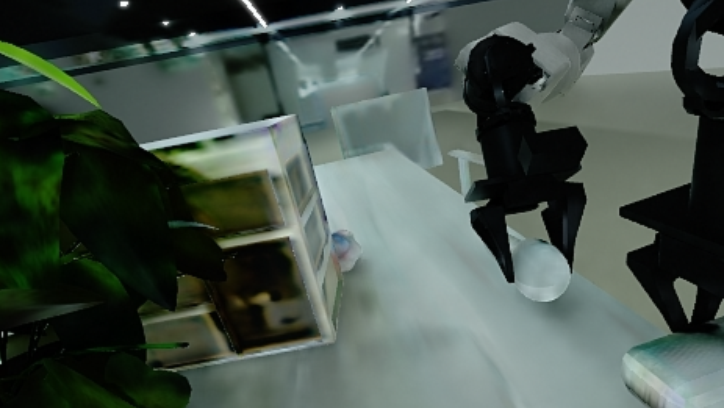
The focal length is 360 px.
farther one between the spot at pixel x=440, y=246 and the spot at pixel x=271, y=185 - the spot at pixel x=440, y=246
the spot at pixel x=354, y=352 distance from lens - 0.376 metres
the small rounded gadget at x=552, y=280 distance to camera - 0.309 metres
camera-to-spot at pixel x=260, y=316 distance - 0.394 metres
the spot at pixel x=640, y=397 or the spot at pixel x=277, y=363 in front - the spot at pixel x=640, y=397
camera range to the spot at pixel x=28, y=277 - 0.162 metres
